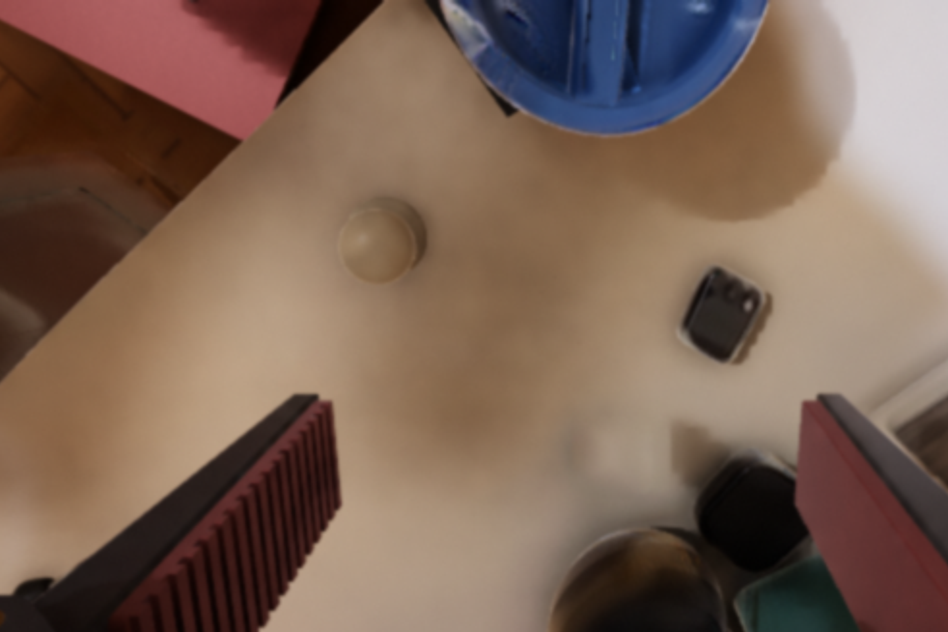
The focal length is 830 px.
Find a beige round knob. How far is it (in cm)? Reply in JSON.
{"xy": [365, 244], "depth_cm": 27.9}
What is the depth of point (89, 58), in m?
1.12
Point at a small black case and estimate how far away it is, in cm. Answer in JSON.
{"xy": [759, 513], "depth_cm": 34.1}
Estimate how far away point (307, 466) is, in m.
0.14
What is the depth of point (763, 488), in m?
0.34
